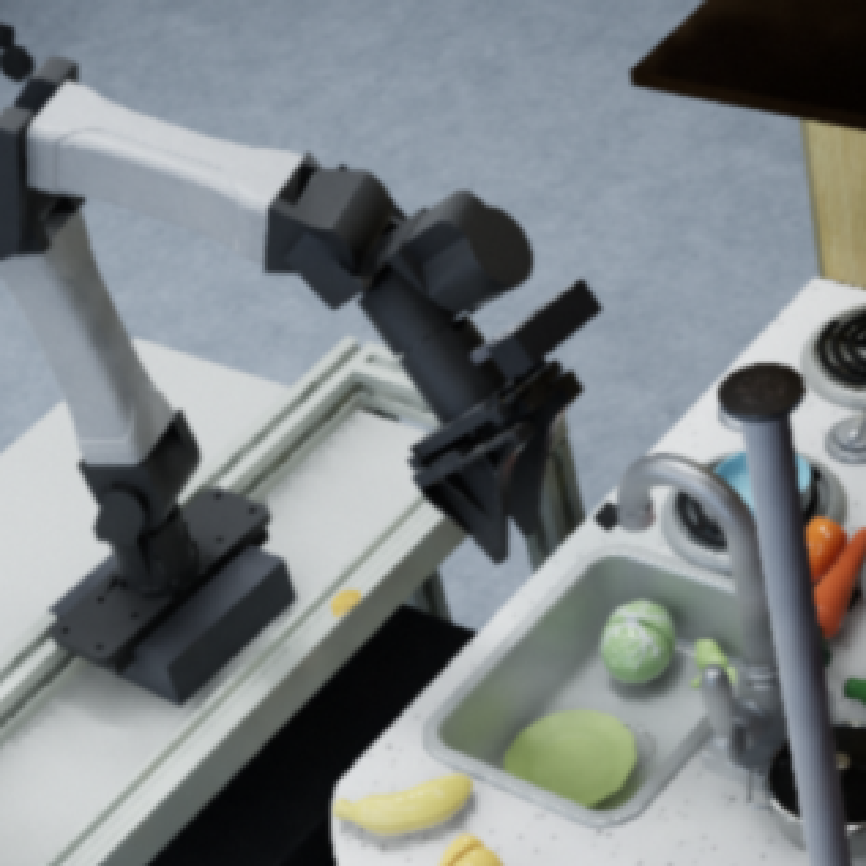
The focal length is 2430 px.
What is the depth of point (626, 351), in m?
2.973
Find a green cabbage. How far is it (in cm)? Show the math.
Position in the image: (635, 640)
Edge pixels: (637, 601), (637, 682)
Size in pixels = 682 − 601 = 81 px
Real size ≈ 6.2 cm
Depth = focal length × real size ÷ size in pixels = 2430 × 6.2 ÷ 81 = 186.0 cm
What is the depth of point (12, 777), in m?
1.896
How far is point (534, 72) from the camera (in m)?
3.531
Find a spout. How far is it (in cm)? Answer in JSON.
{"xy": [706, 487], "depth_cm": 153.8}
